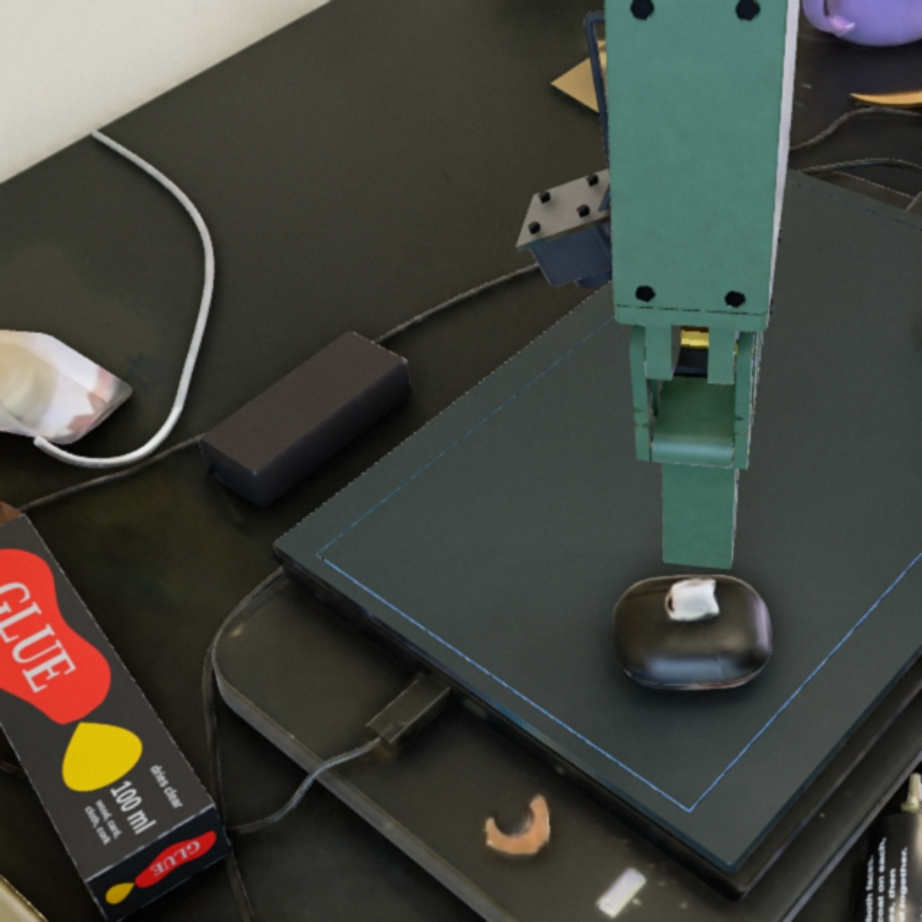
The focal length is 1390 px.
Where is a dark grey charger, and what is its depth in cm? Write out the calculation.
Pixel: (242, 461)
Edges: (220, 481), (391, 353)
Apparent size = sqrt((391 - 220)**2 + (481 - 353)**2) = 214 px
True size ~ 11.0 cm
Distance = focal length * true size / apparent size = 1390 * 11.0 / 214 = 71.4 cm
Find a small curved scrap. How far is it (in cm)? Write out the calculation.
Pixel: (526, 840)
Edges: (488, 848), (548, 821)
Apparent size = sqrt((548 - 488)**2 + (848 - 821)**2) = 66 px
True size ~ 2.4 cm
Distance = focal length * true size / apparent size = 1390 * 2.4 / 66 = 50.5 cm
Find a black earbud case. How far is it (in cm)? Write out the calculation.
Pixel: (722, 636)
Edges: (612, 632), (771, 632)
Apparent size = 771 - 612 = 159 px
True size ~ 5.8 cm
Distance = focal length * true size / apparent size = 1390 * 5.8 / 159 = 50.7 cm
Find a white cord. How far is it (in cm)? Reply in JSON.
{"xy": [74, 458], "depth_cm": 68.0}
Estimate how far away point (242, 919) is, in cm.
52.0
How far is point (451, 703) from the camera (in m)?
0.554
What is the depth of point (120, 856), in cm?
50.1
